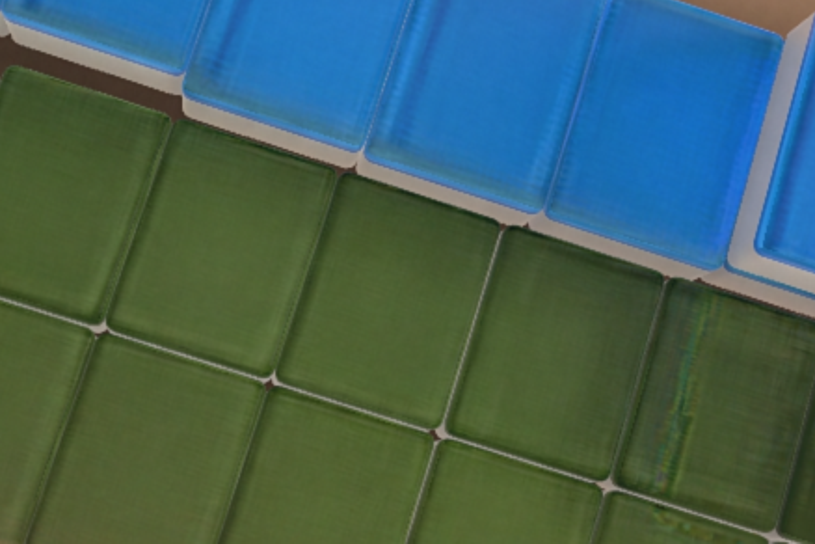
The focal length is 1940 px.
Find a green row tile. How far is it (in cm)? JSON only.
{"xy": [175, 436], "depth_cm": 30.8}
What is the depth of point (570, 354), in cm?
32.0
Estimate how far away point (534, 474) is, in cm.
31.5
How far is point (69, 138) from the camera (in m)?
0.315
